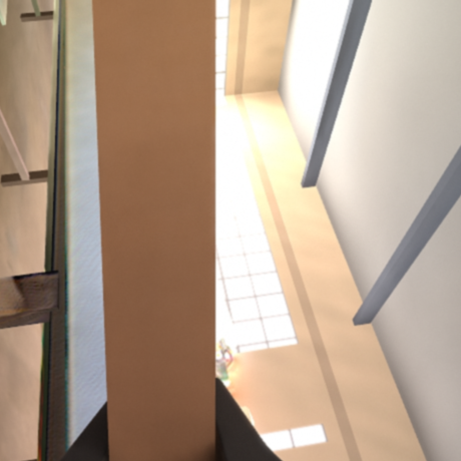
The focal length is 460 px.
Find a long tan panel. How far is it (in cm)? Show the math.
Pixel: (165, 402)
Opposite edges: (101, 240), (215, 240)
Apparent span = 215 - 101 = 114 px
Real span ≈ 1.8 cm
Depth = focal length · real span / apparent span = 460 · 1.8 / 114 = 7.3 cm
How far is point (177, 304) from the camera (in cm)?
7.5
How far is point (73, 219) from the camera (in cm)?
63.8
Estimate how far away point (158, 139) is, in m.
0.071
